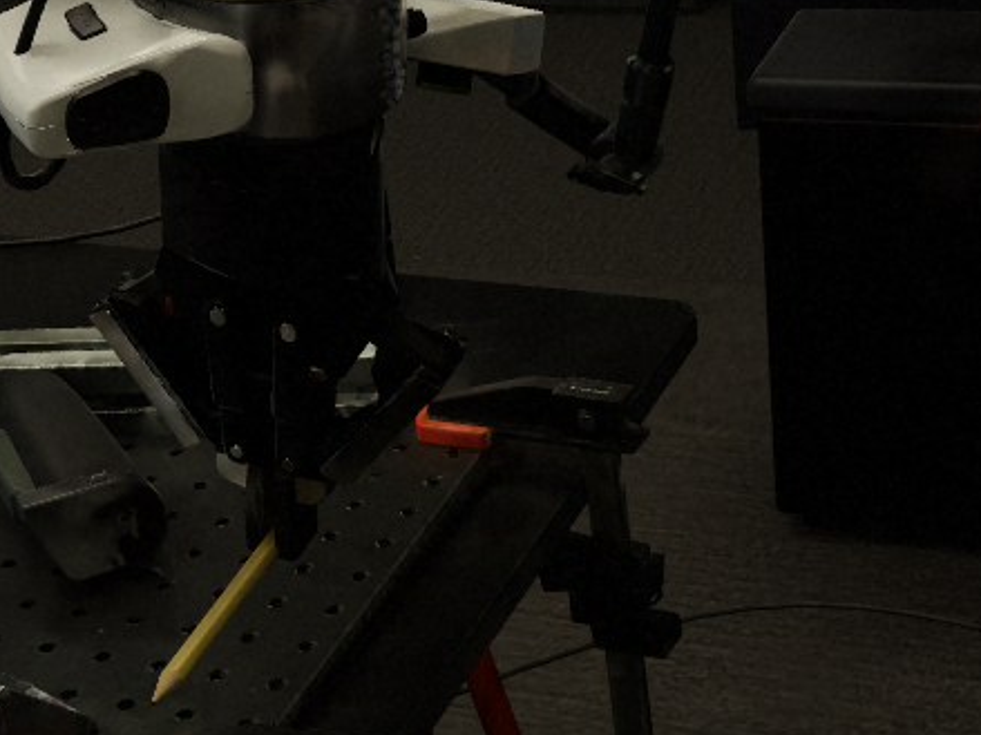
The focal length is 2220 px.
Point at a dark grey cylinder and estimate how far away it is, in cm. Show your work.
Pixel: (81, 492)
Endpoints: (11, 514), (111, 433)
Size in the image = √((111 − 11)² + (514 − 433)²) = 129 px
Real size ≈ 5.4 cm
Distance = focal length × real size / size in the image = 2220 × 5.4 / 129 = 92.9 cm
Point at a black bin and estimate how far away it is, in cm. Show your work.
Pixel: (962, 304)
Endpoints: (920, 526), (928, 11)
Size in the image = √((928 − 920)² + (526 − 11)²) = 515 px
Real size ≈ 52.4 cm
Distance = focal length × real size / size in the image = 2220 × 52.4 / 515 = 225.9 cm
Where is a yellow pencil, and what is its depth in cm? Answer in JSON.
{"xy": [264, 552], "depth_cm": 78.2}
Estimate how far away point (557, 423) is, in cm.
96.7
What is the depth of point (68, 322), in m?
1.183
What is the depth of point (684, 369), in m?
2.714
